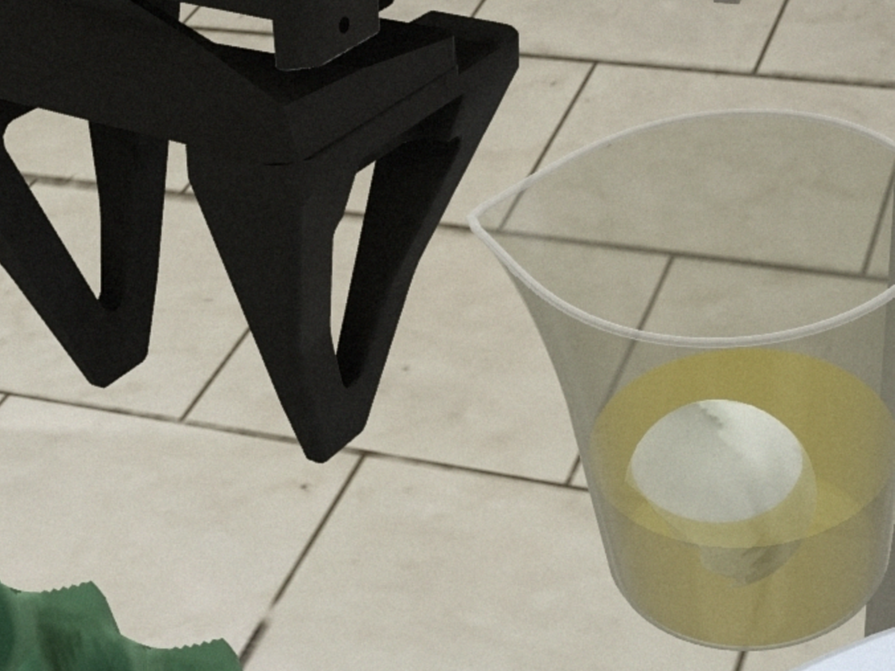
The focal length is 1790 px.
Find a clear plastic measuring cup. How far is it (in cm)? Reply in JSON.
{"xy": [712, 470], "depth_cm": 40.0}
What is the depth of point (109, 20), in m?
0.266
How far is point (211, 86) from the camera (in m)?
0.260
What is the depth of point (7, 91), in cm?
28.2
